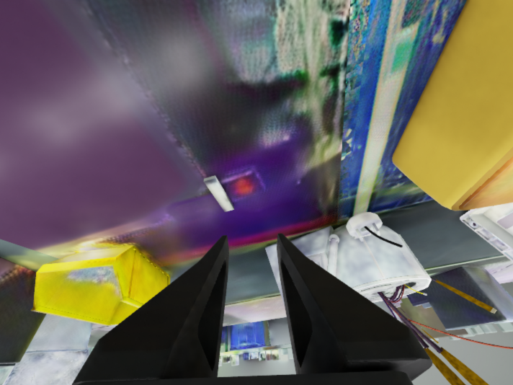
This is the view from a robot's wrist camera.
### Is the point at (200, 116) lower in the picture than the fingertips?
no

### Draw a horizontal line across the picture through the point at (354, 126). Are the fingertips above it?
no

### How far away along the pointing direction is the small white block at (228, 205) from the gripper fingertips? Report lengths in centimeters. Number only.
10

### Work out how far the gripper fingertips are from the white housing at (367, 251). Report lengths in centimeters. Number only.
18

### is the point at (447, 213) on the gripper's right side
yes

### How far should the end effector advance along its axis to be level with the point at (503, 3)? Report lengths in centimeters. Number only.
4

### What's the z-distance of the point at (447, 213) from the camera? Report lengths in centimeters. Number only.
29

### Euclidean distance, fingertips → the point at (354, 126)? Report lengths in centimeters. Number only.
14

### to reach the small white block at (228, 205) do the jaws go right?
no

